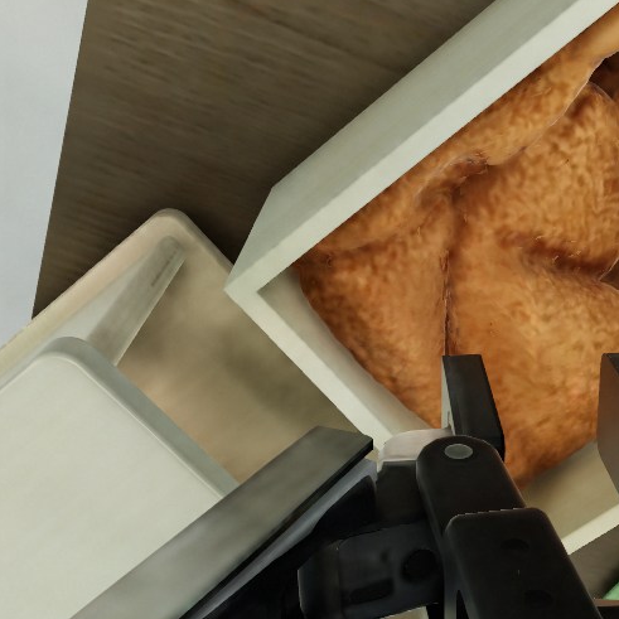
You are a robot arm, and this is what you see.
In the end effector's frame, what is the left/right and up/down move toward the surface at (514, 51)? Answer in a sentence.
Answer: Move the gripper 0.3 cm to the left and 6.3 cm up.
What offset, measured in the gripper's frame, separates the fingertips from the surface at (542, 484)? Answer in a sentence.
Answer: Shift 1.6 cm to the right, 5.8 cm down and 6.4 cm forward.
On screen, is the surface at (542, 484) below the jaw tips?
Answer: Yes.
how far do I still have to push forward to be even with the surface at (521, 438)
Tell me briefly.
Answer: Roughly 6.3 cm ahead of the tips.
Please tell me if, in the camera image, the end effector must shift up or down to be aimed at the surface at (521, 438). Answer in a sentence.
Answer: Go down to aim at the surface at (521, 438).
